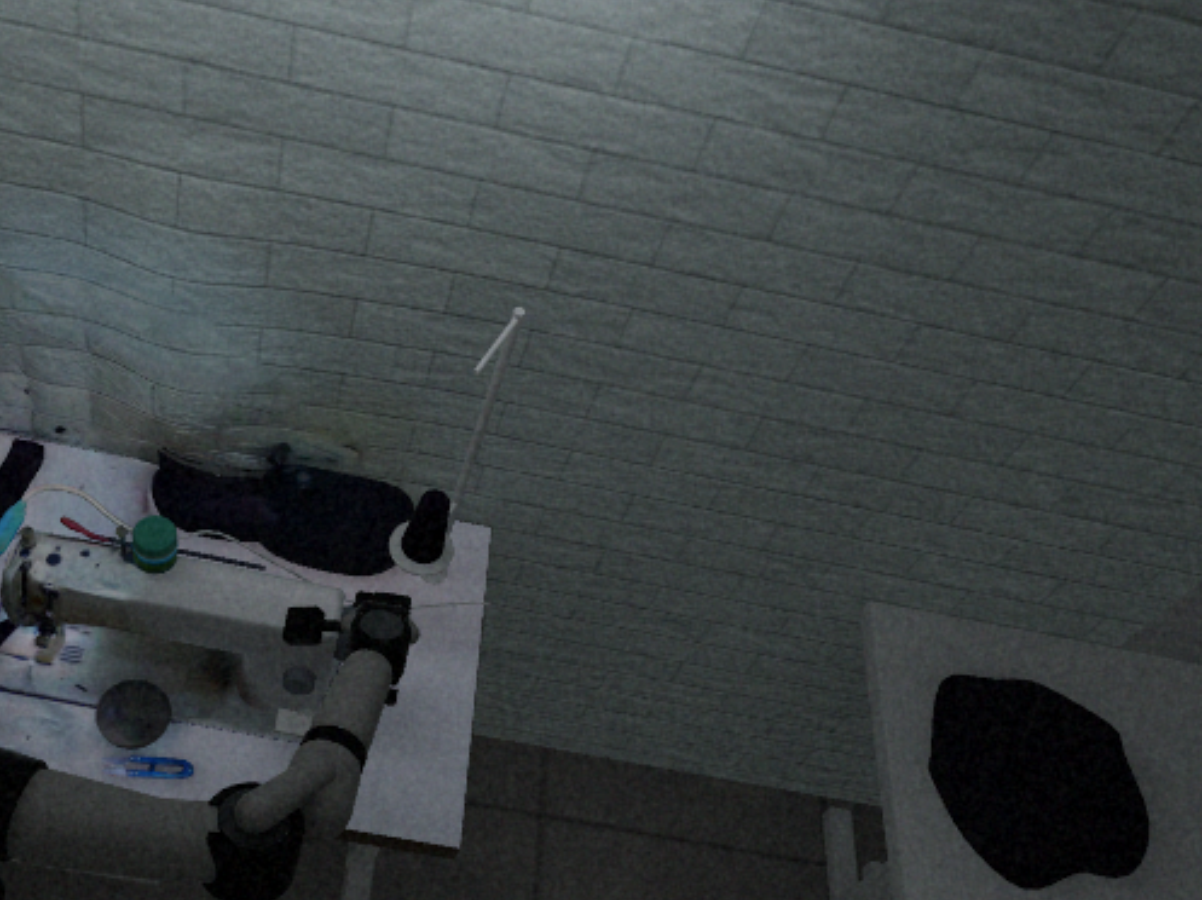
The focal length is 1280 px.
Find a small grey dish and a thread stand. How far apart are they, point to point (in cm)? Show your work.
Small grey dish: at (124, 707), depth ≈ 171.8 cm
Thread stand: at (443, 564), depth ≈ 171.7 cm
Gap in the image plane ≈ 47.1 cm
Depth gap = 171.8 - 171.7 = 0.1 cm
Total distance = sqrt(gap in the image plane^2 + depth gap^2) = sqrt(47.1^2 + 0.1^2) = 47.1 cm
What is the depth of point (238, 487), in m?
1.89
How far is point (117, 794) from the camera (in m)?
1.08
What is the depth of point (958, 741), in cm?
187.0
